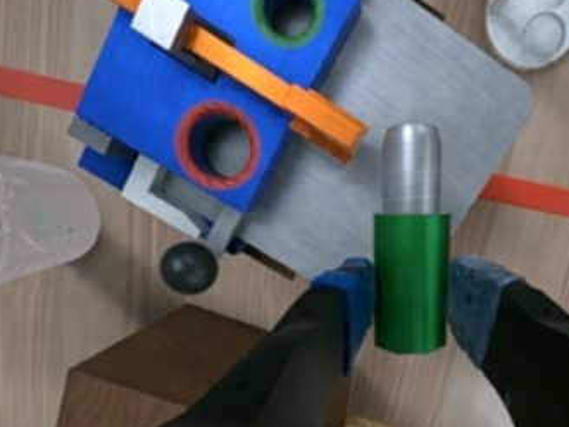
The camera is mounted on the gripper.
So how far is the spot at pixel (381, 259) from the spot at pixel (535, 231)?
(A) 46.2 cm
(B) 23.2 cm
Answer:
B
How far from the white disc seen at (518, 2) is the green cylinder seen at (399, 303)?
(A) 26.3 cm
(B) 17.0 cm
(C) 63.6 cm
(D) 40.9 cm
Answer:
A
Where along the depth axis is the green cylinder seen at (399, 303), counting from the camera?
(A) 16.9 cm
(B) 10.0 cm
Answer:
B
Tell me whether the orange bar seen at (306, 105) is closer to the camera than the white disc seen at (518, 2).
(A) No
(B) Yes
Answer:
B
